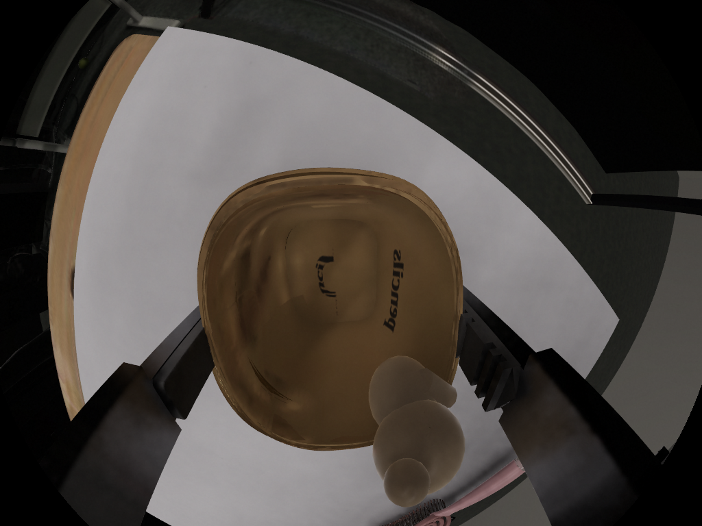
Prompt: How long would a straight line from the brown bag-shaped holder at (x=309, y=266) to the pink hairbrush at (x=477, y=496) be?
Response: 288 millimeters

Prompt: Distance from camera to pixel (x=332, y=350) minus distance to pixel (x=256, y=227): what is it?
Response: 34 millimeters

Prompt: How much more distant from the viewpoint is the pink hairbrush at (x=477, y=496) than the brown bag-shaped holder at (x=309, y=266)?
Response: 41 millimeters

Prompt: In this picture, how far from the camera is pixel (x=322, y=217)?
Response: 113 millimeters

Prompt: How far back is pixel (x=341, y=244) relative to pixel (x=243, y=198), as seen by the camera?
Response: 73 millimeters

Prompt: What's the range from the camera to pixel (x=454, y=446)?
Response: 39 millimeters

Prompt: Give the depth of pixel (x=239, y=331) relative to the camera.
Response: 70 millimeters

